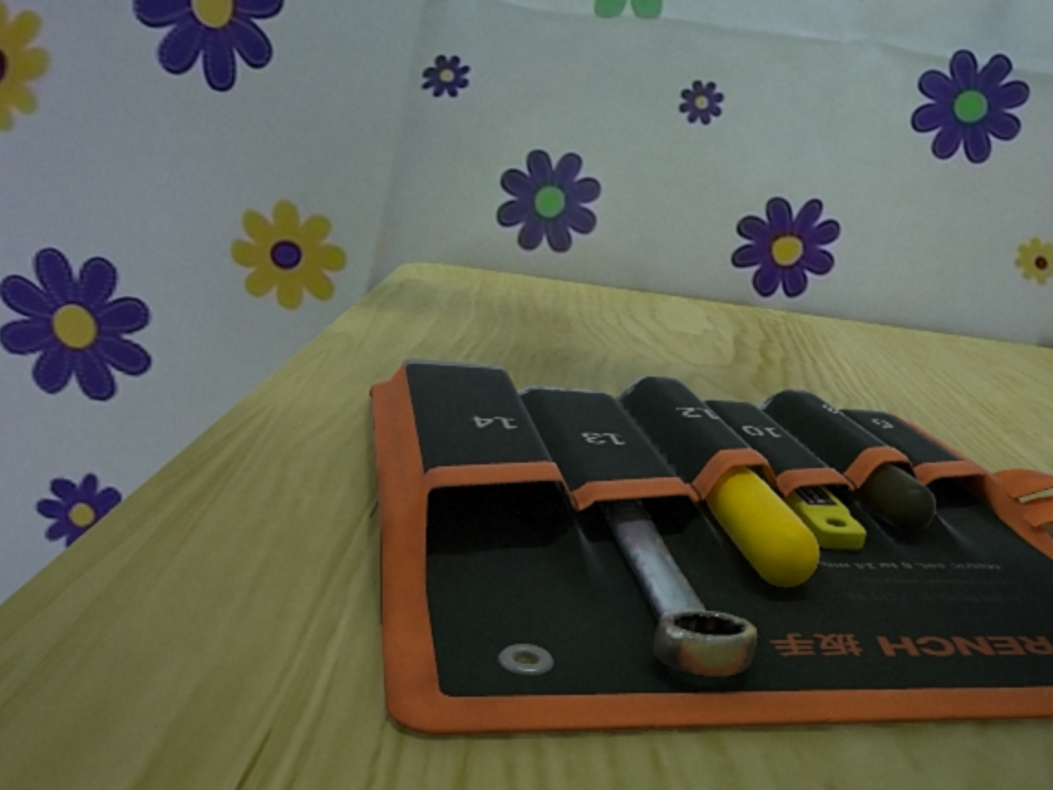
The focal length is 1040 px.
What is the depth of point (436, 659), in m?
0.21
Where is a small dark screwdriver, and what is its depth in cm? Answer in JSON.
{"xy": [883, 498], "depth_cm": 31.1}
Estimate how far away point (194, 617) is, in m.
0.21
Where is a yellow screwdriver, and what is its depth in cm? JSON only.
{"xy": [733, 494], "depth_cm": 28.2}
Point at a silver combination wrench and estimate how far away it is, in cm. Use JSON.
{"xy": [666, 593], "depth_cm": 24.0}
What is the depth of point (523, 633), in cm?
22.3
